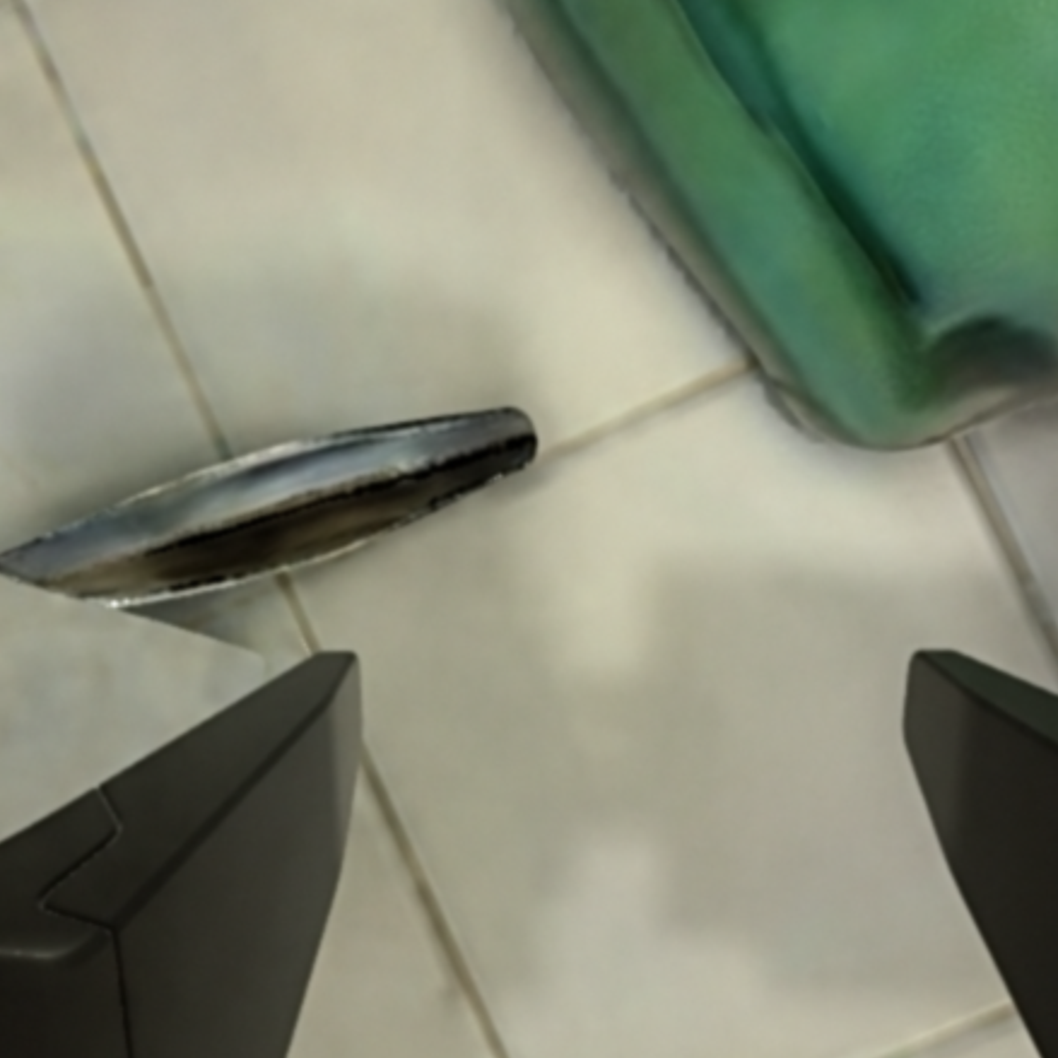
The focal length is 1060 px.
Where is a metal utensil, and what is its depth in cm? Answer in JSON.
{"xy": [268, 500], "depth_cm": 17.3}
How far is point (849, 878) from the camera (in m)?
0.171
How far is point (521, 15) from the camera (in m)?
0.169
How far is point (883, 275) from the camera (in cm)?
16.2
